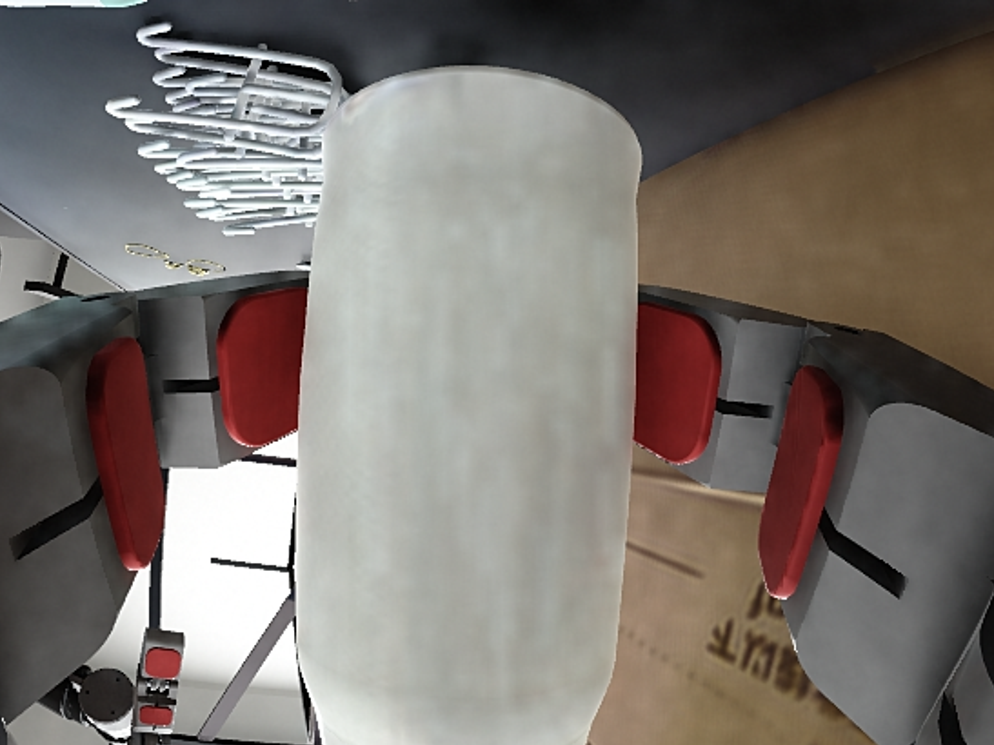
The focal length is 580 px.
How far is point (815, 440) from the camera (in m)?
0.064
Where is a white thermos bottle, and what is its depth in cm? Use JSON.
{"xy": [478, 544], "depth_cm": 8.5}
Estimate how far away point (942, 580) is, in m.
0.045
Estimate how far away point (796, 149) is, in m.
0.143
